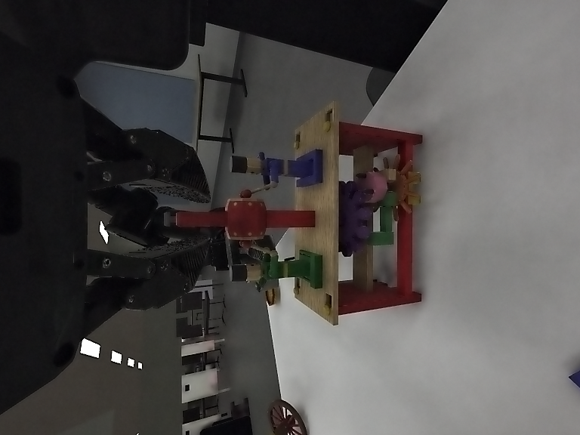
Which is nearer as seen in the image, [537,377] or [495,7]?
[537,377]

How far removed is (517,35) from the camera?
193mm

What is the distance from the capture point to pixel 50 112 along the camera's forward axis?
62 millimetres

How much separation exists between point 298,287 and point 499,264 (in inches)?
7.10

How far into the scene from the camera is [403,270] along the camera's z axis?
256 mm

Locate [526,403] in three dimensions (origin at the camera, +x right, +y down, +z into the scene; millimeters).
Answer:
(169, 133, 188)

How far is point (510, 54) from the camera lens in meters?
0.197

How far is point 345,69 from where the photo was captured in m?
1.702

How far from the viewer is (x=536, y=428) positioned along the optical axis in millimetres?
182

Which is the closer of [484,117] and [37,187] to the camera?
[37,187]

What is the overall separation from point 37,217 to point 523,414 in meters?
0.298

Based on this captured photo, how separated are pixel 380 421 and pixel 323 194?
0.983 feet

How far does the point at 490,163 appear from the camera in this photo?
8.23 inches

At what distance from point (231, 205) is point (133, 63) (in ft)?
1.109

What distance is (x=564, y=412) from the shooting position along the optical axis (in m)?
0.170

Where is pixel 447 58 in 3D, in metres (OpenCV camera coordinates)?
(0.145, -0.147, 0.242)

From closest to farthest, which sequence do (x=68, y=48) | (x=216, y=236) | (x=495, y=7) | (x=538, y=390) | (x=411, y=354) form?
(x=538, y=390)
(x=495, y=7)
(x=411, y=354)
(x=68, y=48)
(x=216, y=236)
